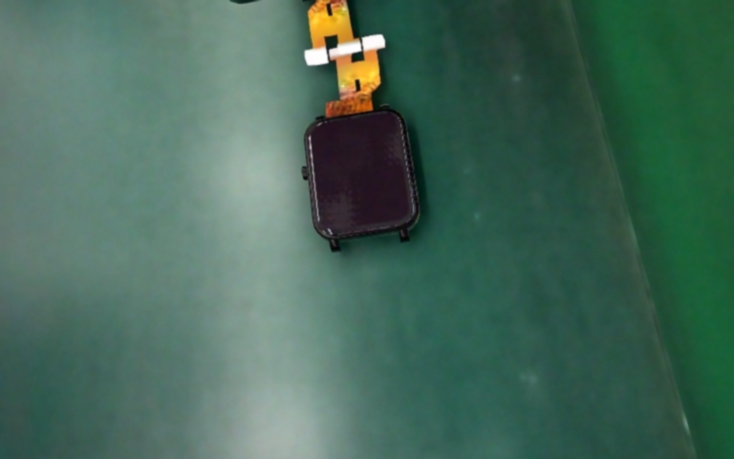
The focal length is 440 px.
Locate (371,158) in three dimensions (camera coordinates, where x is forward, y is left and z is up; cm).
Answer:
(15.5, -0.2, 2.5)

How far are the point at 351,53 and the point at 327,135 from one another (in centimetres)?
3.7

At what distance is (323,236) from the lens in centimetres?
15.1

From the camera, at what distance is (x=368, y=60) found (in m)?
0.169

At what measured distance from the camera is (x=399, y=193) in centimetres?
15.1

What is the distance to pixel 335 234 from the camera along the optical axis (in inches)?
5.96

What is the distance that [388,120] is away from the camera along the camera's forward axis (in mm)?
157

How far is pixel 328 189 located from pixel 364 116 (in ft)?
0.099

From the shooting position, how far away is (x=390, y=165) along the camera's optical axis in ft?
0.504

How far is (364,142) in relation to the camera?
0.513ft

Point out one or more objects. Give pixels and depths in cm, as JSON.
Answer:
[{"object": "black housing", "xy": [387, 230], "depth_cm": 15.0}]

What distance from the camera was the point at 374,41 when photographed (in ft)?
0.565

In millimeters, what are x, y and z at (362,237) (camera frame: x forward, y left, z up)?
(153, 1, -3)
